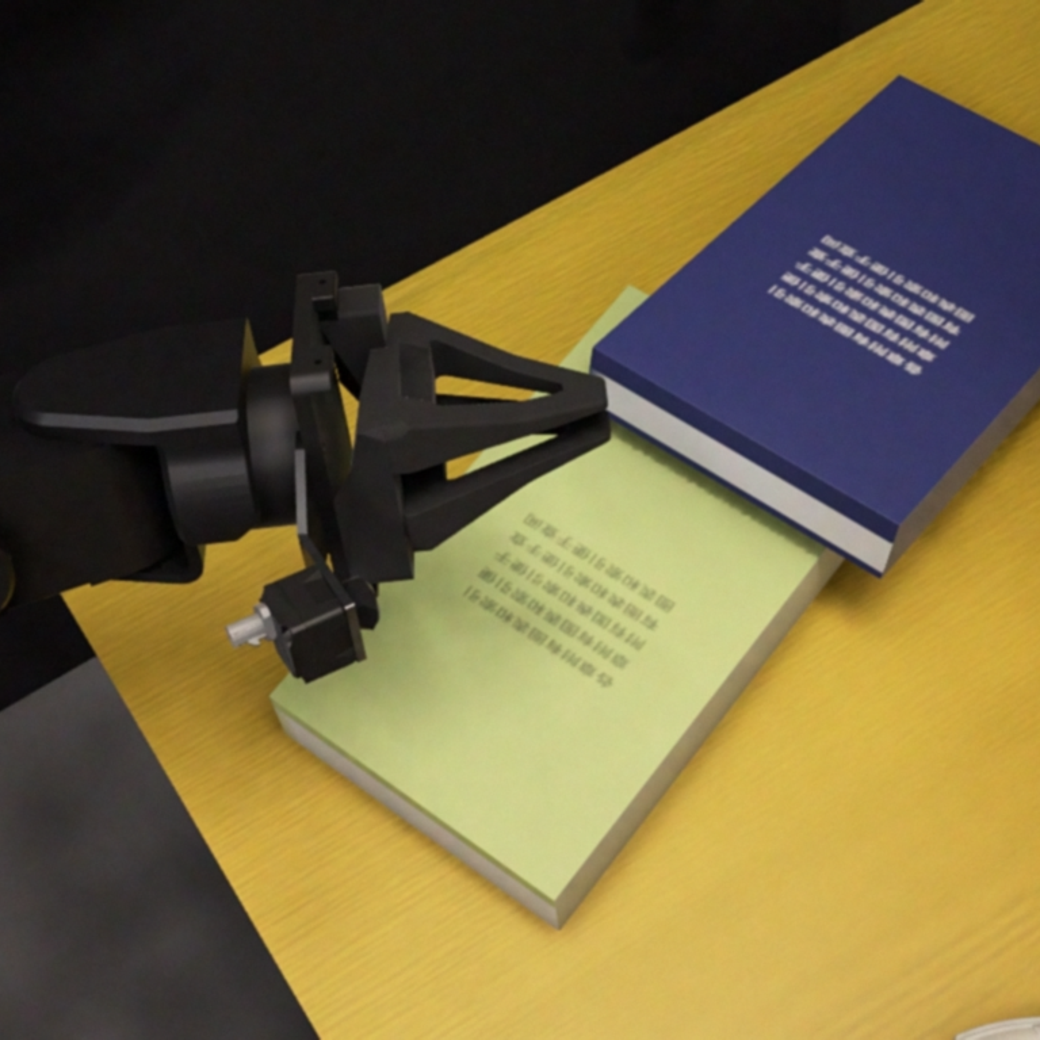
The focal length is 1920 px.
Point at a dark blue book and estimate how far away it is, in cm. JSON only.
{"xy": [786, 363], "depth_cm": 83.4}
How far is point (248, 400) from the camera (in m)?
0.649
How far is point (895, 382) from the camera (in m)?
0.829
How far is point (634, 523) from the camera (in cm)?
84.6
